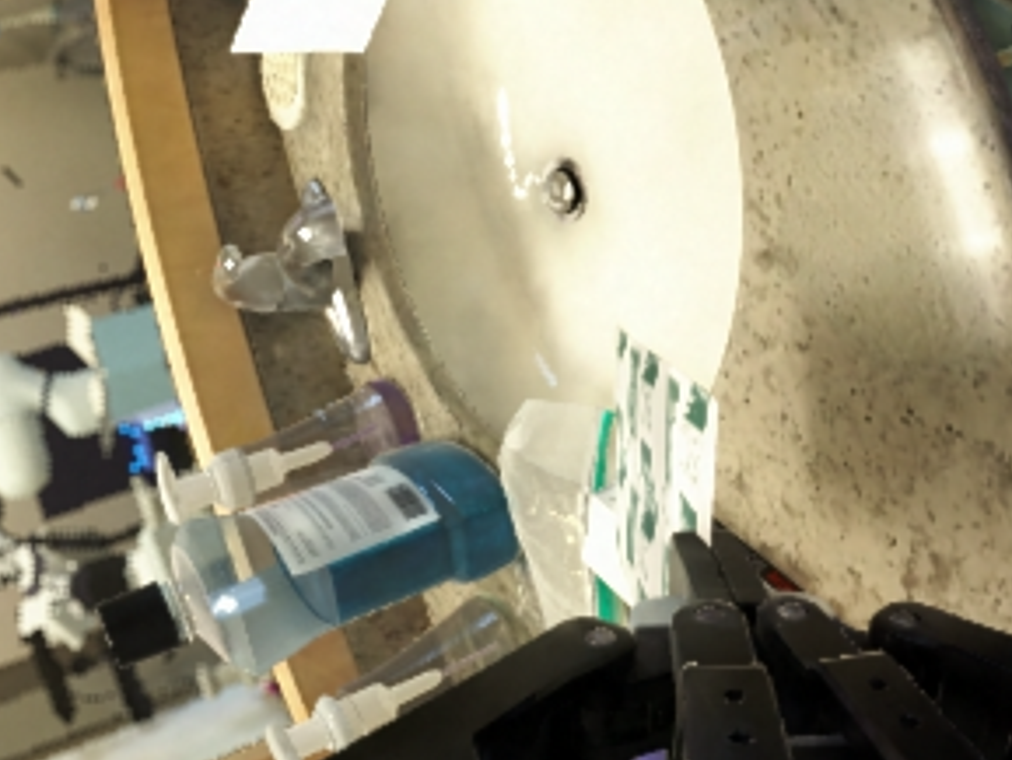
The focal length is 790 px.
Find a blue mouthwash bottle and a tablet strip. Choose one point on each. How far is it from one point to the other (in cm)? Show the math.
Blue mouthwash bottle: pixel (414, 534), depth ≈ 47.1 cm
Tablet strip: pixel (677, 446), depth ≈ 17.8 cm
Offset across the image ≈ 11.7 cm
Depth offset = 47.1 - 17.8 = 29.3 cm
Distance = sqrt(offset across the image^2 + depth offset^2) = sqrt(11.7^2 + 29.3^2) = 31.5 cm
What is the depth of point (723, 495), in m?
0.366
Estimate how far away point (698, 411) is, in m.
0.163
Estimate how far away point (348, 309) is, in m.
0.605
